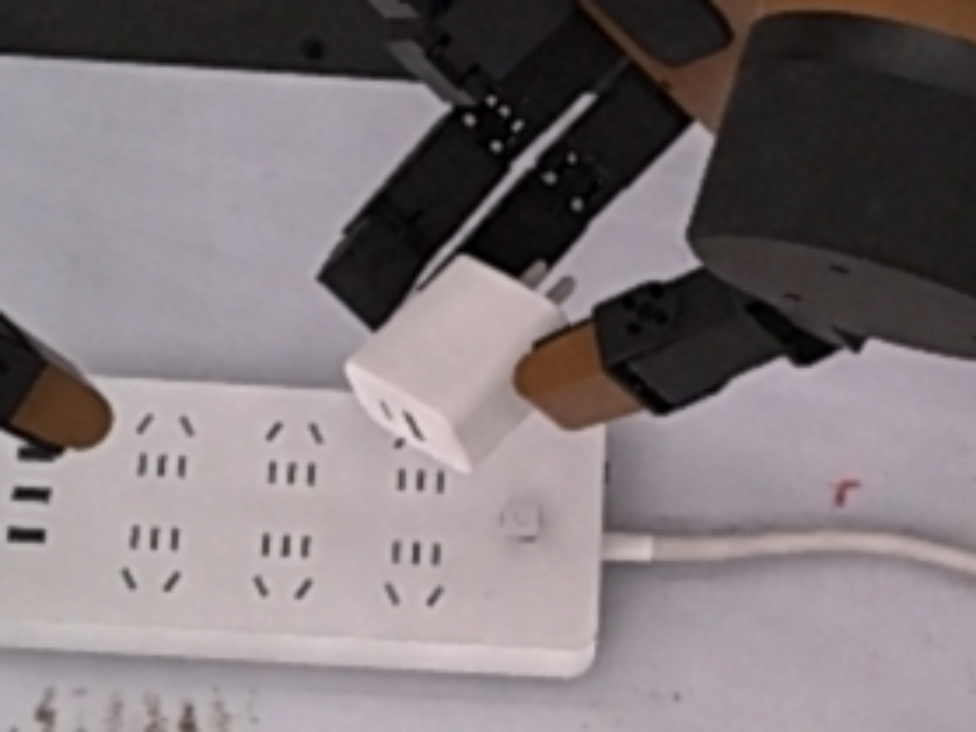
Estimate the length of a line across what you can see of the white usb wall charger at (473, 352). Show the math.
Actual span ≈ 5.6 cm
Endpoints: (395, 432), (534, 292)
Span in pixels = √((534 − 395)² + (432 − 292)²) = 197 px
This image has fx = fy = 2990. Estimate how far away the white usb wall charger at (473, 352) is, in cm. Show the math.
Depth = focal length × actual span / span in pixels = 2990 × 5.6 / 197 = 85.0 cm
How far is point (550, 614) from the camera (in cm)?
95.6
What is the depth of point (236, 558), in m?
0.96
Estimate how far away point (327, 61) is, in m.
1.36
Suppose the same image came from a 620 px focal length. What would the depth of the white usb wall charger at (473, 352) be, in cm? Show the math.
Depth = focal length × actual span / span in pixels = 620 × 5.6 / 197 = 17.6 cm
